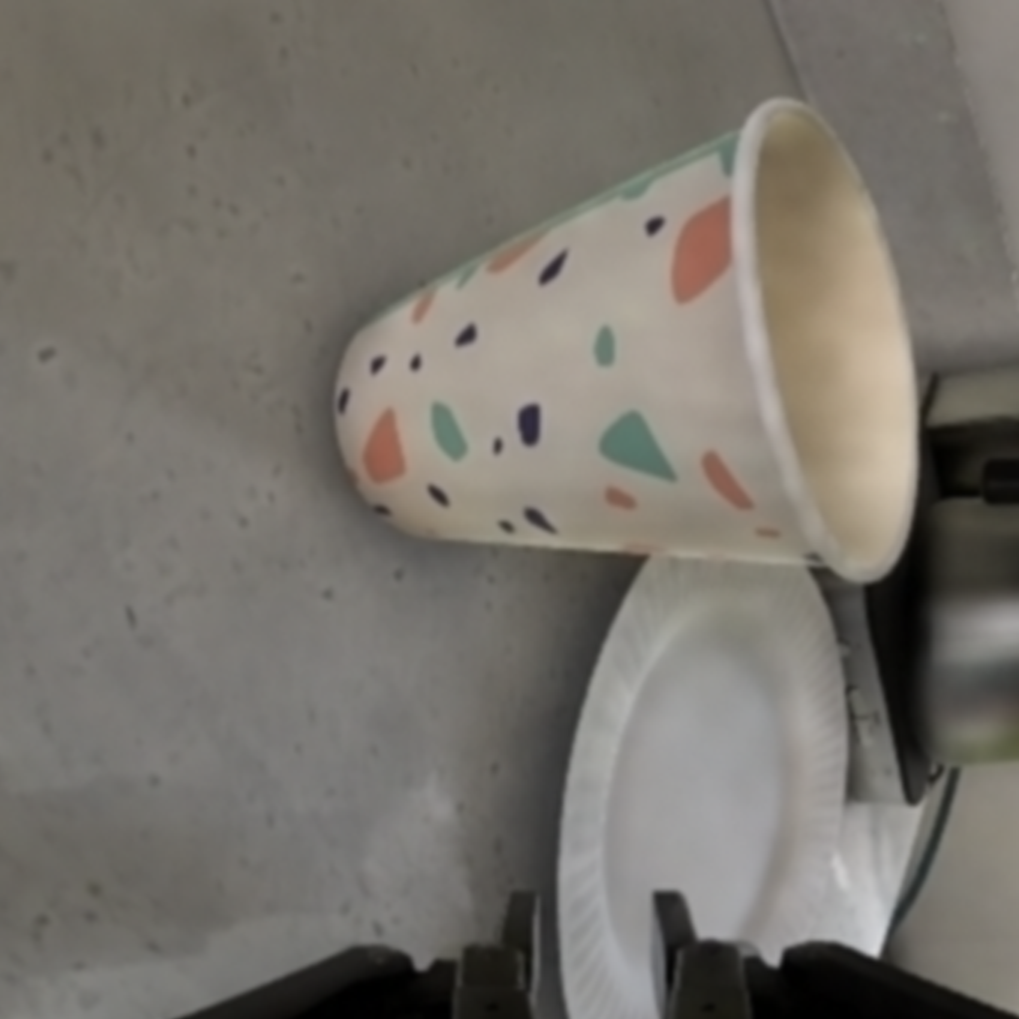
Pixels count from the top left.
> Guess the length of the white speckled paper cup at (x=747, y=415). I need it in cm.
11.3 centimetres
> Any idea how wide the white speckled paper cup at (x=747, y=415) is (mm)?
69 millimetres
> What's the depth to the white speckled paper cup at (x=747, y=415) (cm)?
11.5 centimetres
